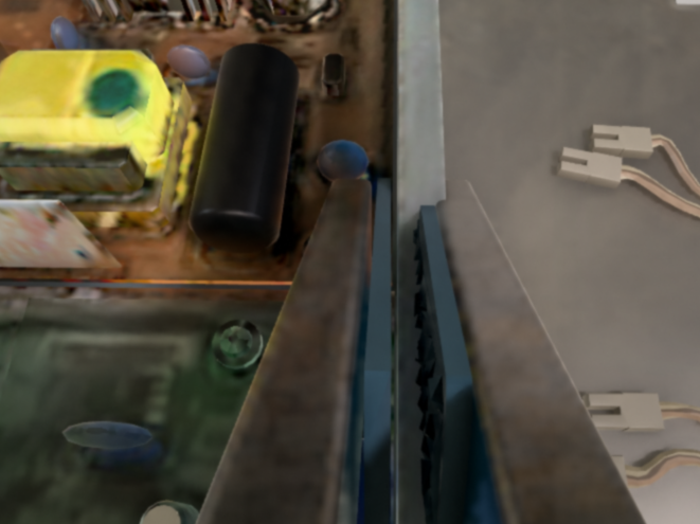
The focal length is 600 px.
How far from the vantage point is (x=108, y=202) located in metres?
0.108

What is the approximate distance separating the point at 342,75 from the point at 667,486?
9.9cm

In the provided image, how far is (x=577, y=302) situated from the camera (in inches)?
4.72

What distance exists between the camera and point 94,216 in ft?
0.361

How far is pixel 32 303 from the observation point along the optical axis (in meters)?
0.111

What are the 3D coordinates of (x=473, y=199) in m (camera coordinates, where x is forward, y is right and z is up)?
(0.082, 0.017, 0.009)

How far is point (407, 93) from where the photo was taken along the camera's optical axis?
9.0 centimetres

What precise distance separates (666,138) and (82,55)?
0.400ft

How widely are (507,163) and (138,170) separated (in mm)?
78

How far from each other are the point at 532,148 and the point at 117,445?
10.4 centimetres

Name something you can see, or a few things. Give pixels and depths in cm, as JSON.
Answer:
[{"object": "cable plug", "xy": [590, 167], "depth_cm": 12.9}, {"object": "thin cable", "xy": [640, 477], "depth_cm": 10.3}]

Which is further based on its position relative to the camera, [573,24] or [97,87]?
[573,24]

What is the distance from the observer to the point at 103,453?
9.9cm

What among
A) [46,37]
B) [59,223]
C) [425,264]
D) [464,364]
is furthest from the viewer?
[46,37]

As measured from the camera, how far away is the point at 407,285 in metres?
0.077

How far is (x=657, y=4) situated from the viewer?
15.3 centimetres

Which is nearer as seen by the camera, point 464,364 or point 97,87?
point 464,364

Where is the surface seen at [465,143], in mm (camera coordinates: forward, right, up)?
(136, 26, 27)
